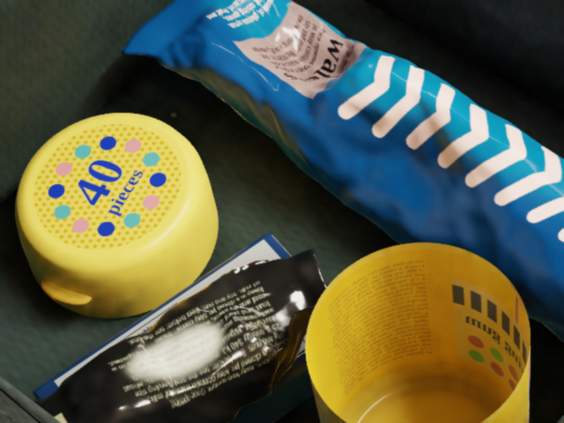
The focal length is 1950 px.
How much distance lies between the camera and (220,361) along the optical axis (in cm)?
48.1

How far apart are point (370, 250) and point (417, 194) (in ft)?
0.10

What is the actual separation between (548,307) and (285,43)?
11.5 centimetres

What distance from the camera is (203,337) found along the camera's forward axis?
485 millimetres

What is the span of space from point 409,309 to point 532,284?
32 mm

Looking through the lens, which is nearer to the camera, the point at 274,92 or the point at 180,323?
the point at 180,323

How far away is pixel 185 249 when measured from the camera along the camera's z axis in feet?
1.73

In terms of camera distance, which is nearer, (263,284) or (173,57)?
(263,284)

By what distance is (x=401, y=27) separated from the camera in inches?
22.98

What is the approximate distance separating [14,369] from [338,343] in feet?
0.33

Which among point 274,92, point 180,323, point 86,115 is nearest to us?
point 180,323

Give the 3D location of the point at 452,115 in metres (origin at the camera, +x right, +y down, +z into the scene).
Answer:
(0.044, -0.025, 0.509)

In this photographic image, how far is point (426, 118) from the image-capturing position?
1.683 feet

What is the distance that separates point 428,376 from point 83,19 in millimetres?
140

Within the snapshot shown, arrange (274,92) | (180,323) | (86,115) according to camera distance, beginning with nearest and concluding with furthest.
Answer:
(180,323)
(274,92)
(86,115)

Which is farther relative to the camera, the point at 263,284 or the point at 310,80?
the point at 310,80

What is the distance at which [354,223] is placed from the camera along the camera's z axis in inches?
21.53

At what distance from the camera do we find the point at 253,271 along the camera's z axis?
50.0 cm

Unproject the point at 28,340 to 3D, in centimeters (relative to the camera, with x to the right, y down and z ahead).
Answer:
(-7.0, 3.6, 53.7)

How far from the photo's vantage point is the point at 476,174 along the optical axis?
50.4 cm

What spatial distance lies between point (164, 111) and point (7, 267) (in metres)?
0.07

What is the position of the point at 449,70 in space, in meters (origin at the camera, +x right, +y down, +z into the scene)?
(0.049, -0.041, 0.573)

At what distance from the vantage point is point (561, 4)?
20.51 inches
